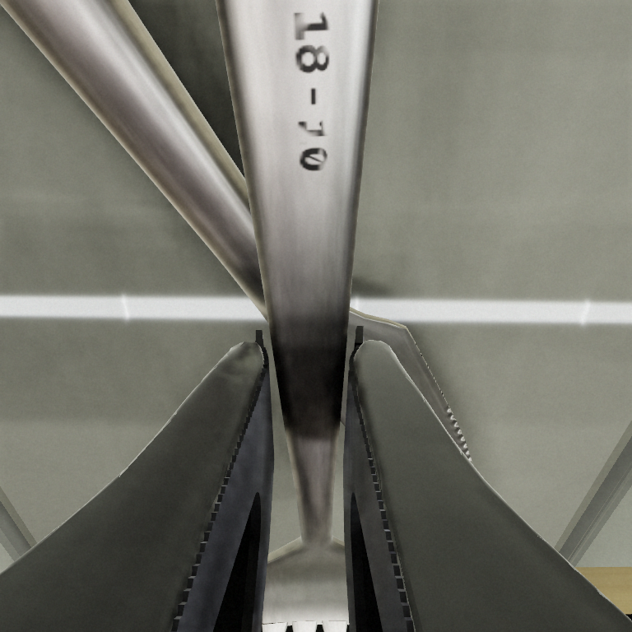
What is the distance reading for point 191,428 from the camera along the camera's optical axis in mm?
66

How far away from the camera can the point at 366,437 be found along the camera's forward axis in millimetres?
65

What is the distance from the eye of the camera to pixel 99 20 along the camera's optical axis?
3.11 inches

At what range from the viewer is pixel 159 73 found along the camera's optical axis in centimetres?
8.5

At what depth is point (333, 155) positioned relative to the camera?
0.215 ft

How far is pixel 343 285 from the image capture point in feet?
0.250

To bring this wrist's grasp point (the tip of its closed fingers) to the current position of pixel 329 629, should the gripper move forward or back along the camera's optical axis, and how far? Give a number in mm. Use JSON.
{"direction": "forward", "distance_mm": 54}

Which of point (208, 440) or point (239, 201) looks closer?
point (208, 440)

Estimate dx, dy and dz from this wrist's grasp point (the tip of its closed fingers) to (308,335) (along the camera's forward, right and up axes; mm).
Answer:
(-14, 0, 6)

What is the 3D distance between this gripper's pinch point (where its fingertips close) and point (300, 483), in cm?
1.7

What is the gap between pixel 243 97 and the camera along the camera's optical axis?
6.2 centimetres

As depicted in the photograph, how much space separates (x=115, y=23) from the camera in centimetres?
8.0

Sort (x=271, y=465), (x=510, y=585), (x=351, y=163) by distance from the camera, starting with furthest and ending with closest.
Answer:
(x=271, y=465) → (x=351, y=163) → (x=510, y=585)

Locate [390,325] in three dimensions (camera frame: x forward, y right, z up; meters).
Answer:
(0.121, 0.012, -0.002)

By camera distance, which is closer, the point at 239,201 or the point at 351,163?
the point at 351,163

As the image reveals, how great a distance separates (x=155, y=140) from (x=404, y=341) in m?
0.055

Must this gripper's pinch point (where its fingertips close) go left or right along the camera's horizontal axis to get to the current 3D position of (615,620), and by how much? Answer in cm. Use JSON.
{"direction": "right", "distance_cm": 1.8}

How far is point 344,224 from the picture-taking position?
71 mm

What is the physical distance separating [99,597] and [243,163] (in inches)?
1.53

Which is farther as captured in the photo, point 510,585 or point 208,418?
point 208,418

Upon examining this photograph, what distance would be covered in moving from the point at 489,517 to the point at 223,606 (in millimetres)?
38

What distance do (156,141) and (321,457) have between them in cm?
4.5

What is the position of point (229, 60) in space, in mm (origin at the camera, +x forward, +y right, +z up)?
(60, -7, 21)

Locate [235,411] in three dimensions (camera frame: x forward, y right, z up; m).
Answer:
(0.070, -0.008, -0.009)

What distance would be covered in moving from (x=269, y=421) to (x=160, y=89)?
41 millimetres

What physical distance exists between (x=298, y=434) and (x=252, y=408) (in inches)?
0.88

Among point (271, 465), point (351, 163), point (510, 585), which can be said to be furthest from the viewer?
point (271, 465)
